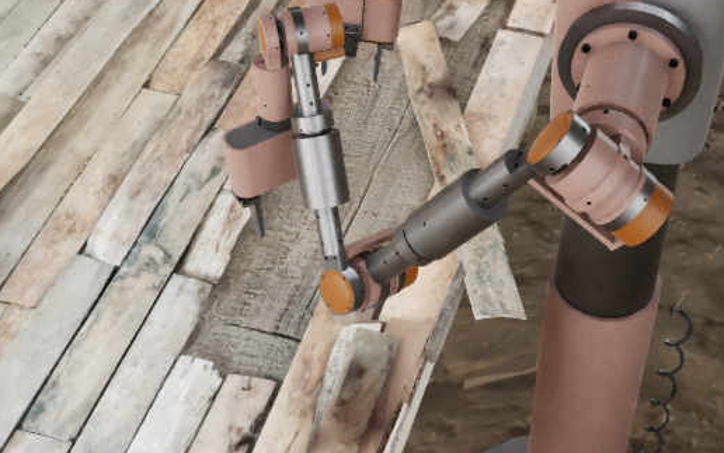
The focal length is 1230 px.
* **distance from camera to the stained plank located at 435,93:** 7.0 feet
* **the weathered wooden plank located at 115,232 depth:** 6.4 feet
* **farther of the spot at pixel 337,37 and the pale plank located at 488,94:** The pale plank located at 488,94
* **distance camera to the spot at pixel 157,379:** 5.7 feet
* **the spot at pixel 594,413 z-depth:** 6.8 feet
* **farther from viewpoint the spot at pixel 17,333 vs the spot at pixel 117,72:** The spot at pixel 117,72
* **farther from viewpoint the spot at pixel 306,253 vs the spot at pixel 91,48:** The spot at pixel 91,48
